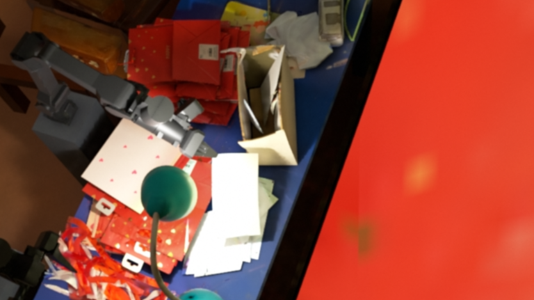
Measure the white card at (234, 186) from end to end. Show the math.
Physical size ≈ 19.3 cm
Edge pixels: (234, 153), (236, 236)
Apparent size = √((236 − 234)² + (236 − 153)²) = 83 px
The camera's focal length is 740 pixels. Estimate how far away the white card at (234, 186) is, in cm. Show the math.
Distance = focal length × physical size / apparent size = 740 × 19.3 / 83 = 172.1 cm
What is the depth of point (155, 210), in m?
1.303
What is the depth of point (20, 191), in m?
2.494
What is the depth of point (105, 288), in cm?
174.9
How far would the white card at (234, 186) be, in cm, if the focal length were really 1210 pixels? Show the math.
Distance = focal length × physical size / apparent size = 1210 × 19.3 / 83 = 281.4 cm
